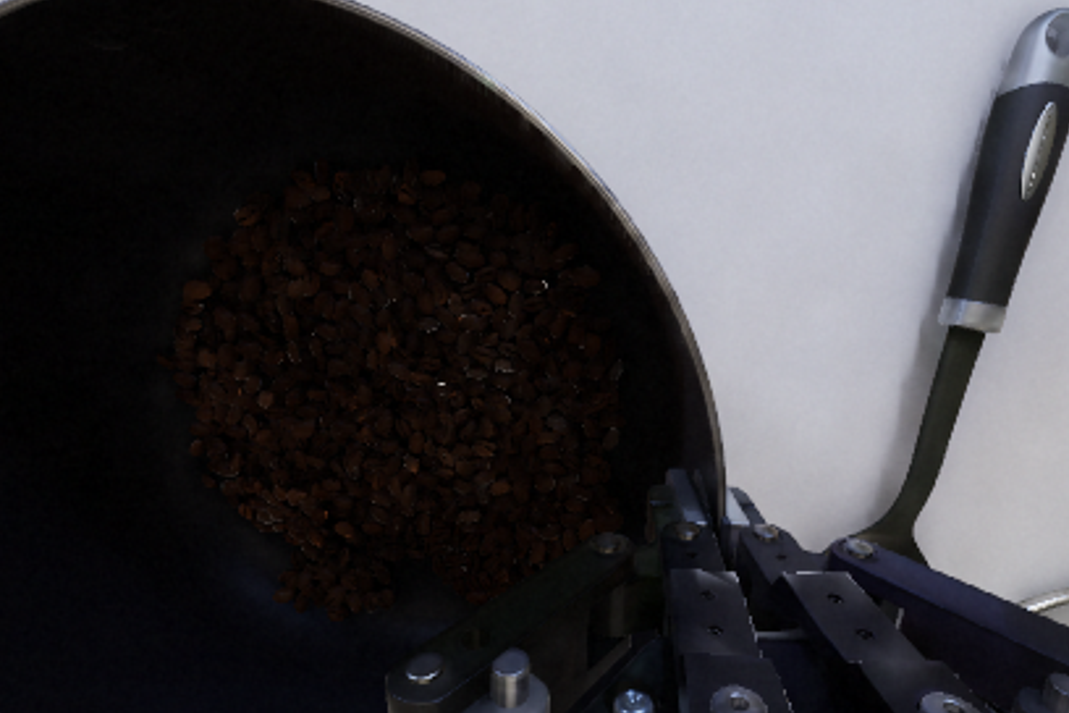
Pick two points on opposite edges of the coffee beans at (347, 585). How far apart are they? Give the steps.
True size: about 5.3 cm
Endpoints: (291, 556), (390, 608)
Size in the image = sqrt((390 - 291)^2 + (608 - 556)^2) = 112 px
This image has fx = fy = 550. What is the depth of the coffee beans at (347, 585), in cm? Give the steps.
Depth = focal length * true size / size in the image = 550 * 5.3 / 112 = 26.0 cm
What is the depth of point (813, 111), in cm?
24.1
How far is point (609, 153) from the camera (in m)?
0.248
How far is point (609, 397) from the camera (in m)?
0.227
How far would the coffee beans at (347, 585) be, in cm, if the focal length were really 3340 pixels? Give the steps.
Depth = focal length * true size / size in the image = 3340 * 5.3 / 112 = 158.1 cm
